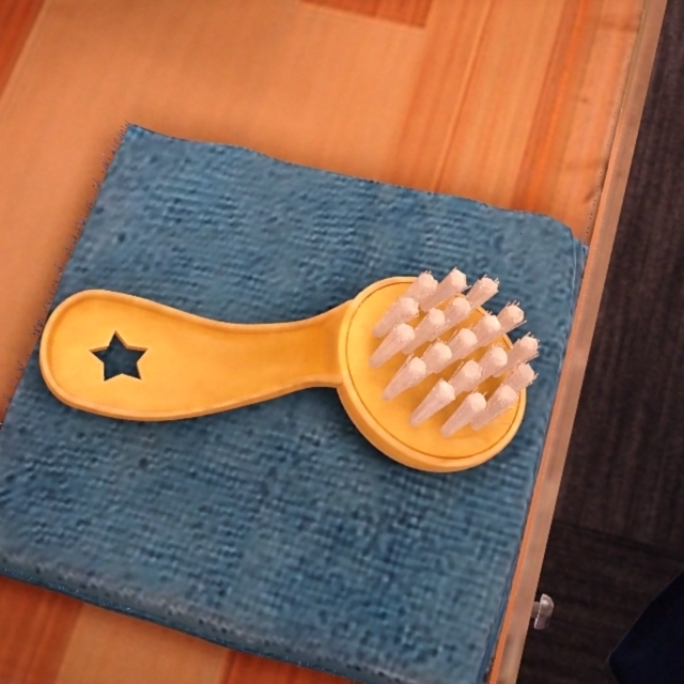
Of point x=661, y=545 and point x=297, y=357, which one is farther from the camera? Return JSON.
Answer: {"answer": "point x=661, y=545"}
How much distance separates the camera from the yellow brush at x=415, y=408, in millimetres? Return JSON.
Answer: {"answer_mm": 266}
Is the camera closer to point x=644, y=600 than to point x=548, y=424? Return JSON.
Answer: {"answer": false}
